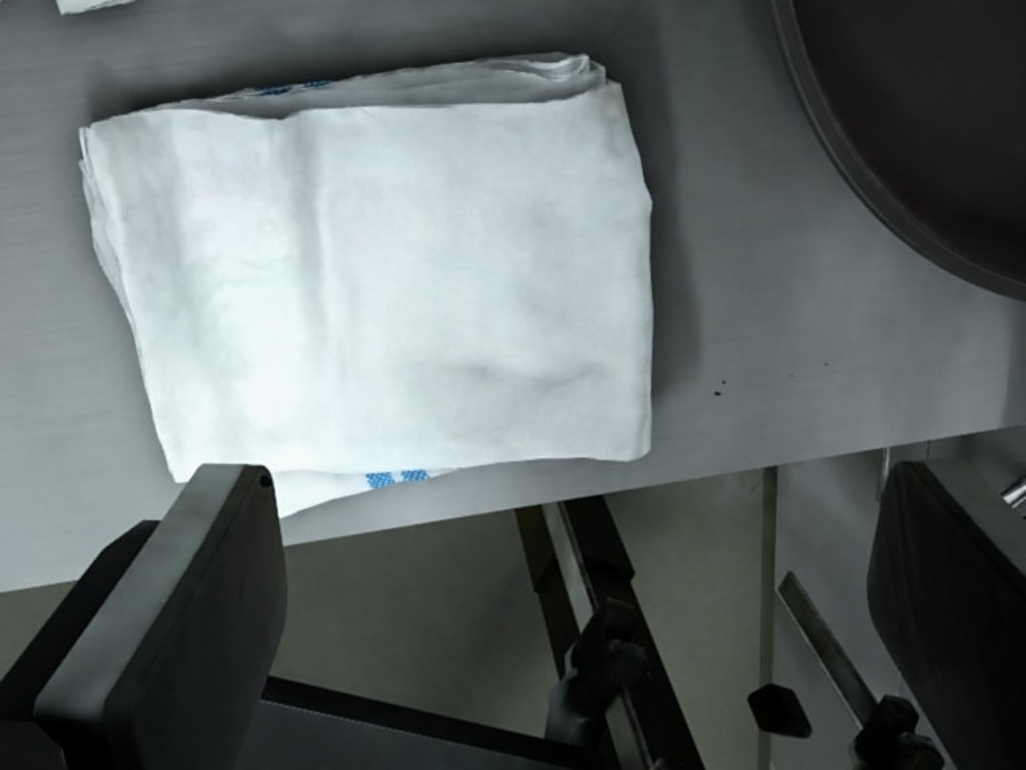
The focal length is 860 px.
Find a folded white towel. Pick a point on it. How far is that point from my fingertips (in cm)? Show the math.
Where the fingertips would meet: at (576, 494), depth ≈ 10.4 cm
Folded white towel: at (460, 223), depth ≈ 29.2 cm
Forward = object depth - fingertip depth = 29.2 - 10.4 = 18.8 cm
Right of the fingertips ≈ -2.6 cm
Down from the fingertips ≈ -6.8 cm
Straight-line distance = √(forward² + right² + down²) = √(18.8² + (-2.6)² + (-6.8)²) = 20.2 cm
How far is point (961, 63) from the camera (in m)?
0.31
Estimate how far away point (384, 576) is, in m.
1.52
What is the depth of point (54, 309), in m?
0.32
